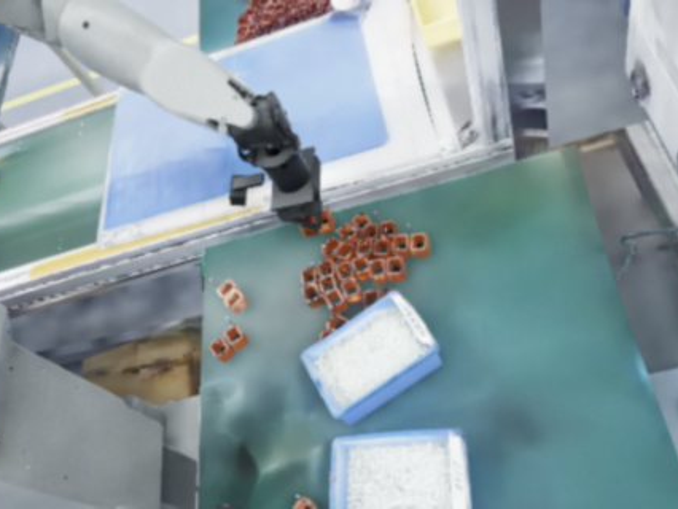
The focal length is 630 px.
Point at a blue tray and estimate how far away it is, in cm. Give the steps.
Pixel: (309, 358)
Edges: (319, 392), (423, 323)
Apparent size = √((423 − 319)² + (392 − 323)²) = 125 px
Real size ≈ 16.3 cm
Depth = focal length × real size / apparent size = 630 × 16.3 / 125 = 82.2 cm
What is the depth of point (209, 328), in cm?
100.0
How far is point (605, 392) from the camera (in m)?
0.76
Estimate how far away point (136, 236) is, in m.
1.14
